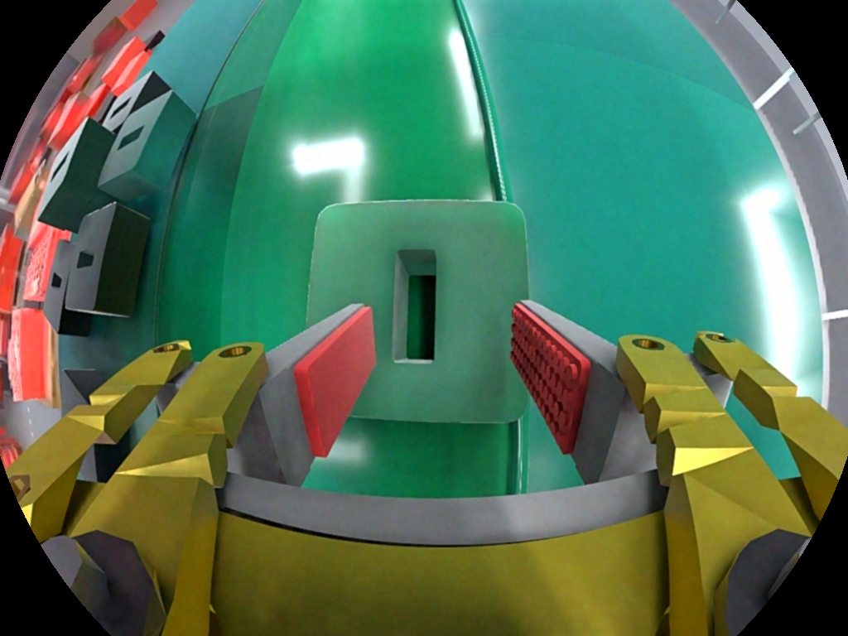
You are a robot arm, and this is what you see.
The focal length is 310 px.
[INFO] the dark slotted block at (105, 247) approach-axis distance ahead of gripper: 5.5 centimeters
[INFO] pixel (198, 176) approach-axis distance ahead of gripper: 12.7 centimeters
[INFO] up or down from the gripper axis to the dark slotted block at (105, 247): Up
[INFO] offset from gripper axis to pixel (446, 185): Right 0.3 centimeters, up 7.2 centimeters
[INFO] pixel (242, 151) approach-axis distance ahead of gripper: 13.1 centimeters
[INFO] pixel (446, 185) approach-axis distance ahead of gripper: 10.6 centimeters
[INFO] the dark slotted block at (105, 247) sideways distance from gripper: Left 29.7 centimeters
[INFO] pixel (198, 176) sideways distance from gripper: Left 23.0 centimeters
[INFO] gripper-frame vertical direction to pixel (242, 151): Up
